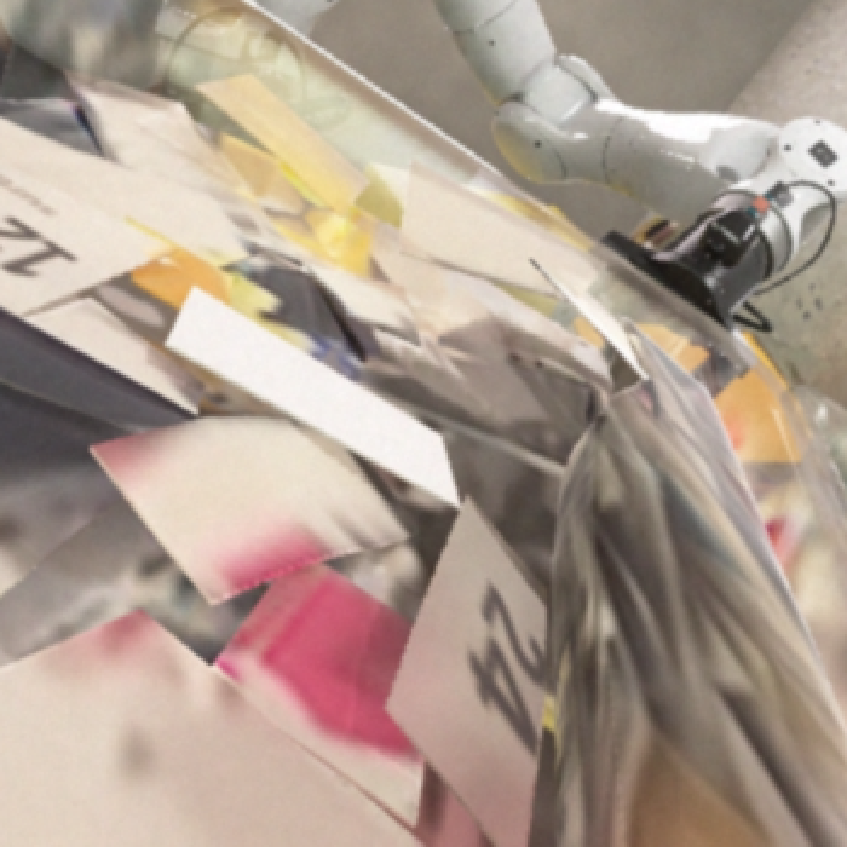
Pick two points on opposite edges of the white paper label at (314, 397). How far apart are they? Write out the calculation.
Real span ≈ 4.6 cm
Endpoints: (179, 315), (454, 482)
Span in pixels = √((454 − 179)² + (482 − 315)²) = 322 px
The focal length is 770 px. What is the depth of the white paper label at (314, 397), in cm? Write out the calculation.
Distance from the camera = focal length × real span / span in pixels = 770 × 4.6 / 322 = 11.0 cm
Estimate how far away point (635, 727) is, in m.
0.081
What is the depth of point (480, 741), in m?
0.073
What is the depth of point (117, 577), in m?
0.078
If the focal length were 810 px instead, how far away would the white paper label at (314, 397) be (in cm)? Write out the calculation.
Distance from the camera = focal length × real span / span in pixels = 810 × 4.6 / 322 = 11.6 cm
